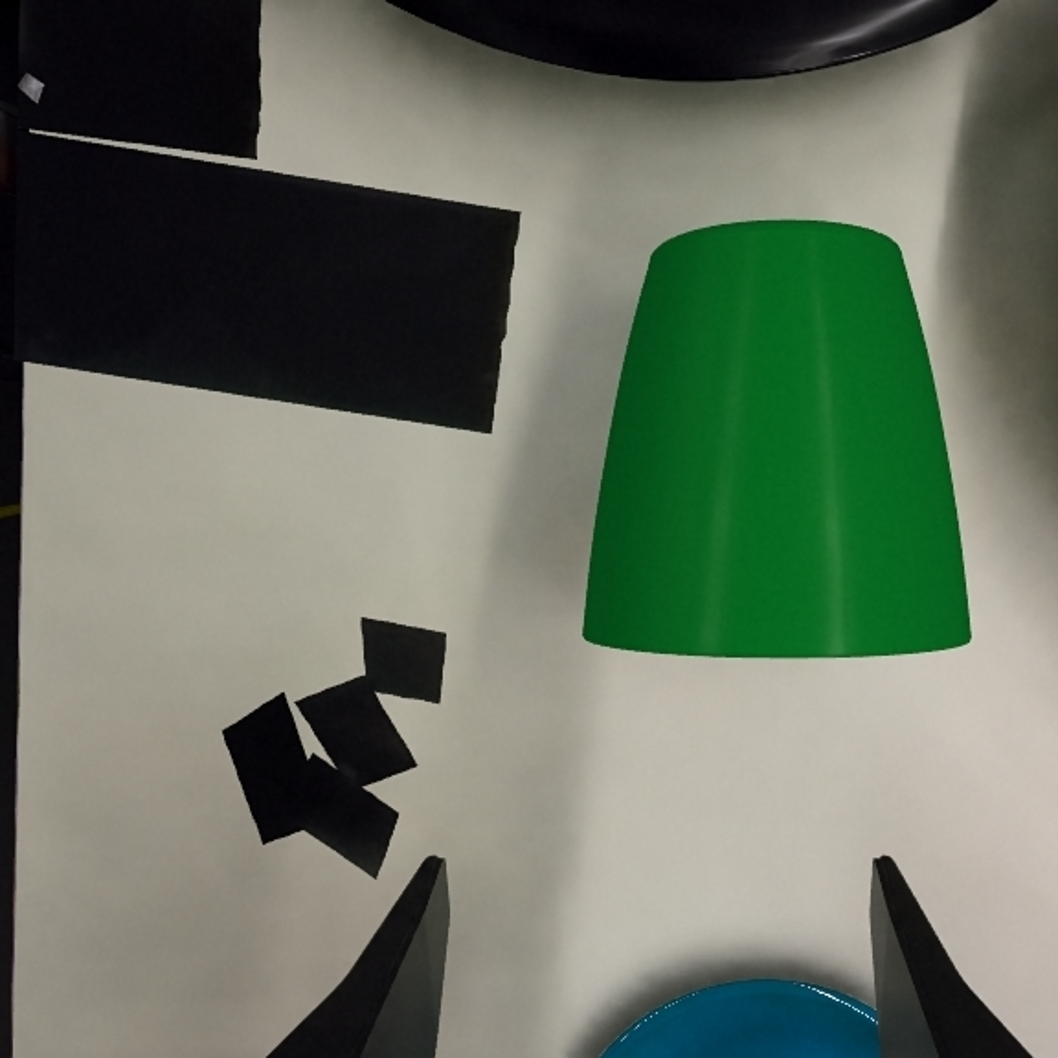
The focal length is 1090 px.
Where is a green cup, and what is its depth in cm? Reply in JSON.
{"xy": [792, 550], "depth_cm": 18.3}
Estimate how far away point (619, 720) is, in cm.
26.5
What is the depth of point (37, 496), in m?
0.249
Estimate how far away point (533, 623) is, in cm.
25.9
